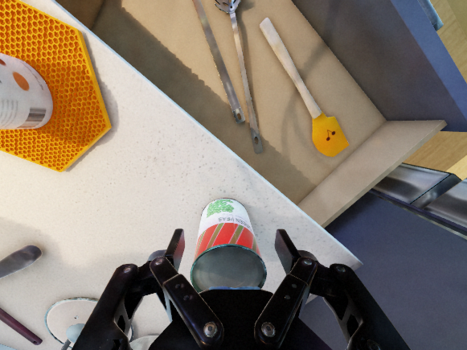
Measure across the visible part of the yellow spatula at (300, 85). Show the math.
Actual size ≈ 31.8 cm
Opposite edges: (265, 19), (337, 154)
Apparent size = √((337 - 265)² + (154 - 19)²) = 153 px
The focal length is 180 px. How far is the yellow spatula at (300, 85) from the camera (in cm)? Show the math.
Distance from the camera = focal length × actual size / apparent size = 180 × 31.8 / 153 = 37.4 cm
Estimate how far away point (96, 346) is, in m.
0.074
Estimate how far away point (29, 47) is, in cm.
18.8
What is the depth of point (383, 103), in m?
0.371
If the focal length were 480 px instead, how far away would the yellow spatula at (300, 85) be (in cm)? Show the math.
Distance from the camera = focal length × actual size / apparent size = 480 × 31.8 / 153 = 99.8 cm
